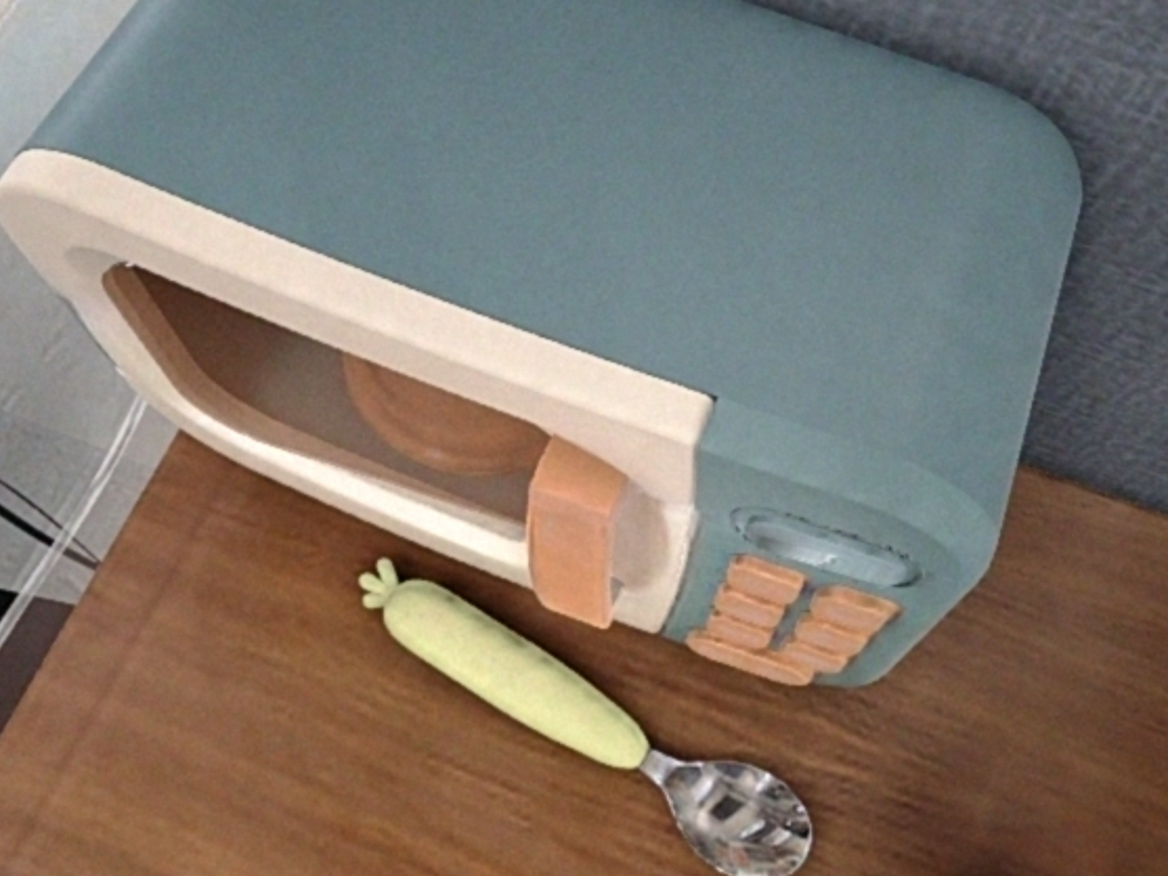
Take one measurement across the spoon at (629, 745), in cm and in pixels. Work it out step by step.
Physical size ~ 15.2 cm
Opposite edges: (373, 574), (802, 860)
Size in pixels = sqrt((802 - 373)**2 + (860 - 574)**2) = 516 px
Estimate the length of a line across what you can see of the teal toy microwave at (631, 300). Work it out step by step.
Physical size ~ 21.4 cm
Opposite edges: (54, 106), (1025, 433)
Size in pixels = sqrt((1025 - 54)**2 + (433 - 106)**2) = 1025 px
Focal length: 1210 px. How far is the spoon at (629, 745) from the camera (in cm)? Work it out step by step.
Distance = focal length * physical size / size in pixels = 1210 * 15.2 / 516 = 35.6 cm
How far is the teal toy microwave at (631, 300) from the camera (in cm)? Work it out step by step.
Distance = focal length * physical size / size in pixels = 1210 * 21.4 / 1025 = 25.3 cm
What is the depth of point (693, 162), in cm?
25.5
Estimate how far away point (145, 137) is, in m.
0.250
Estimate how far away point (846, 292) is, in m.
0.245
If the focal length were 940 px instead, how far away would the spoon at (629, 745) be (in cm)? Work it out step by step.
Distance = focal length * physical size / size in pixels = 940 * 15.2 / 516 = 27.7 cm
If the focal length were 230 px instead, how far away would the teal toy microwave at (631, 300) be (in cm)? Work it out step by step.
Distance = focal length * physical size / size in pixels = 230 * 21.4 / 1025 = 4.8 cm
